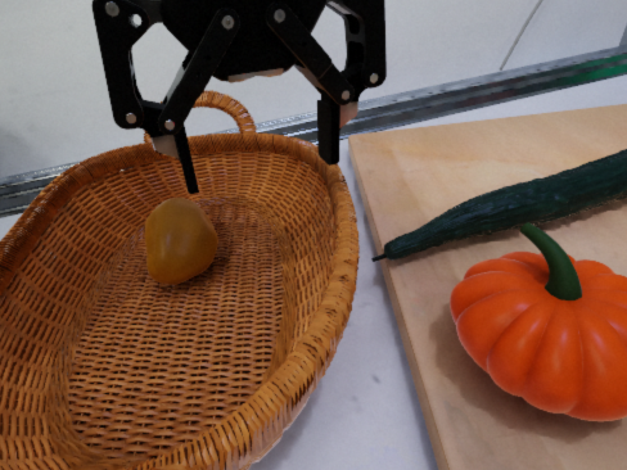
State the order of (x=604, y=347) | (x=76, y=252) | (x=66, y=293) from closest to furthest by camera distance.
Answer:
(x=604, y=347), (x=66, y=293), (x=76, y=252)

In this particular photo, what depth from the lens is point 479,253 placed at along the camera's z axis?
28.8cm

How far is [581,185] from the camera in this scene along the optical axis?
11.58 inches

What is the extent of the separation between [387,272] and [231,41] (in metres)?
0.20

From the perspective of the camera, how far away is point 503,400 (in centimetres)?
20.1

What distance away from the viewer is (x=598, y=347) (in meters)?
0.16

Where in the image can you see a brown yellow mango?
(188, 230)

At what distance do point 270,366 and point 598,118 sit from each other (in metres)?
0.48

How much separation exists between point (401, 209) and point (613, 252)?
0.476ft

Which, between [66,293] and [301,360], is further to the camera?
[66,293]

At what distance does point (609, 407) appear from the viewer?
15.9 centimetres

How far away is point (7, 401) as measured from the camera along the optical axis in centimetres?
19.8

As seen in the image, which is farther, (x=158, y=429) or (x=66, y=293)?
(x=66, y=293)

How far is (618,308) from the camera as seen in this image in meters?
0.17

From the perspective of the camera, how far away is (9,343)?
0.22 meters

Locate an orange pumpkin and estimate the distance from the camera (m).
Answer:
[576,367], 0.161 m

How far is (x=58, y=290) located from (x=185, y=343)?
0.419ft

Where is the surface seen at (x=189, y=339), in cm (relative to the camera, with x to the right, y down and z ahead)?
(-9.4, 7.7, 25.4)

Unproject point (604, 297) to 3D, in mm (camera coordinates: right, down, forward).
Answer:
(125, 26, 178)
